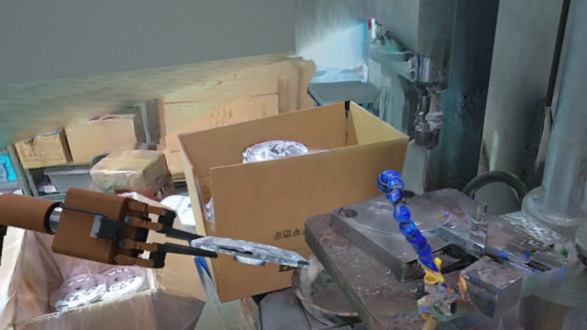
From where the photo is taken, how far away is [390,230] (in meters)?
0.596

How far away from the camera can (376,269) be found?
1.838 ft

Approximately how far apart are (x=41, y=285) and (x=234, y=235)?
1.753ft

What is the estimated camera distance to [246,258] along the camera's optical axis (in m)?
0.530

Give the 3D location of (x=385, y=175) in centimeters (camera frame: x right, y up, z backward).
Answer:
(9.2, -1.0, -46.7)

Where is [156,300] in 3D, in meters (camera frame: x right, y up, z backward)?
(-0.255, -0.251, -0.871)

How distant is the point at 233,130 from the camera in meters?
1.175

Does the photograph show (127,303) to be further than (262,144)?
No

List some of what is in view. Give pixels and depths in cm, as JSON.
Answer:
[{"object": "small metal block", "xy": [484, 277], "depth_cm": 48.4}, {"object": "white disc", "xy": [260, 254], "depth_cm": 48.4}, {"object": "drill chuck", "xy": [430, 139], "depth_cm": 55.1}]

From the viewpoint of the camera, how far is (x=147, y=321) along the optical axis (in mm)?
853

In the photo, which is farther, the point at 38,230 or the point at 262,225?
the point at 262,225

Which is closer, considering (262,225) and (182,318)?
(182,318)

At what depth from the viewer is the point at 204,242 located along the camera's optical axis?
51.0 cm

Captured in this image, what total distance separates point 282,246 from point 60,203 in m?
0.515

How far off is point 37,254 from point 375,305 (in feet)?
3.202

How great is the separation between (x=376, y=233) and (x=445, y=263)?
0.088m

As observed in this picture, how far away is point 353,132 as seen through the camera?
3.956 feet

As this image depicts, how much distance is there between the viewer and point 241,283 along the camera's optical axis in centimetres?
102.2
